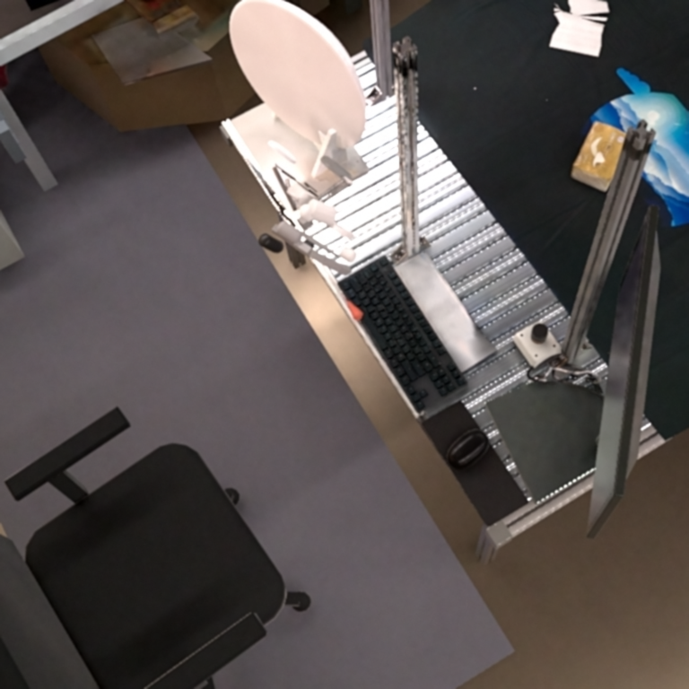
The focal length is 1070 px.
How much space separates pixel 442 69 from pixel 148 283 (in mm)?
1172

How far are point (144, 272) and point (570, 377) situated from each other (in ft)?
4.99

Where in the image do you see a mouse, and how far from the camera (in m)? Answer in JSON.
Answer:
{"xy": [470, 450], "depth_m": 2.236}

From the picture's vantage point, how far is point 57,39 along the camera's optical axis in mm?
3219

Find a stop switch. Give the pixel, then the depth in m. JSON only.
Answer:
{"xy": [533, 345], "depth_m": 2.298}

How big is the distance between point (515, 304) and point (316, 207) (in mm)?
549

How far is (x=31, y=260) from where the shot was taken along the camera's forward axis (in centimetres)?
334.6

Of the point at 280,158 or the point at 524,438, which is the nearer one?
the point at 524,438

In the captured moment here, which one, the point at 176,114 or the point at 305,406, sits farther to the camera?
the point at 176,114

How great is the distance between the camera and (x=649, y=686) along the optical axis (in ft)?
9.11

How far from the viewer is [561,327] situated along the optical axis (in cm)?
236.7

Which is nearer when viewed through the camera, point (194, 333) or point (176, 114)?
point (194, 333)

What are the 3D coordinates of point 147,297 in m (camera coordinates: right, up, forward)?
(-0.600, 0.144, 3.274)

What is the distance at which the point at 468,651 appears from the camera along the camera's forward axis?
283.0 centimetres

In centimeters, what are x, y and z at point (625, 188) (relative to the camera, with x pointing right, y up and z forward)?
(43.2, 23.9, 165.0)

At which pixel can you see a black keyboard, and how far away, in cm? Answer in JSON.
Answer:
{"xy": [388, 325], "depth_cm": 236.7}

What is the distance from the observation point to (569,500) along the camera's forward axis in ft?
7.33

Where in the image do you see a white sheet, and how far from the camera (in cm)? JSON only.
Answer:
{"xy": [587, 41], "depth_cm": 263.8}

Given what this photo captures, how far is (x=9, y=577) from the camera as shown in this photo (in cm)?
220.6

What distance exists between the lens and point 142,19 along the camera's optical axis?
10.564 feet

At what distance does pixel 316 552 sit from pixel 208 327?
75.6 cm
